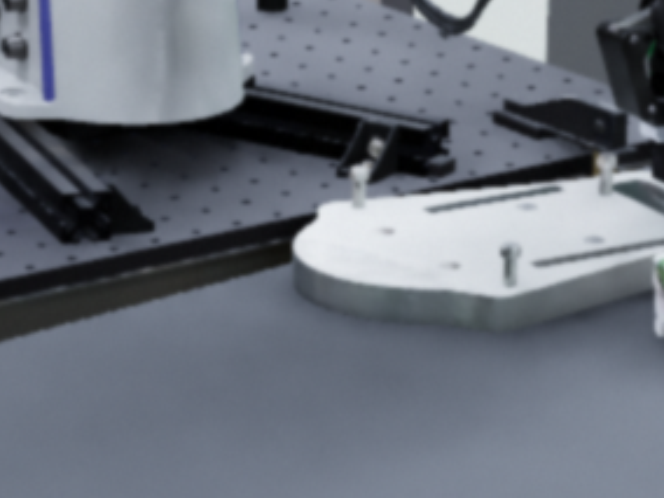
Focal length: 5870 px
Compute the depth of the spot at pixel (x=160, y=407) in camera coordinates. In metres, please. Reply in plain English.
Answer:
Around 3.16 m.
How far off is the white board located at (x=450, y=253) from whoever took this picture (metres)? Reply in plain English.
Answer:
Looks like 3.35 m.
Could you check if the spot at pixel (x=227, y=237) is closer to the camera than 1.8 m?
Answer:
no
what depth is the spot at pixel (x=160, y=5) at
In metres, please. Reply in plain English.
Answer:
Maybe 3.49 m.
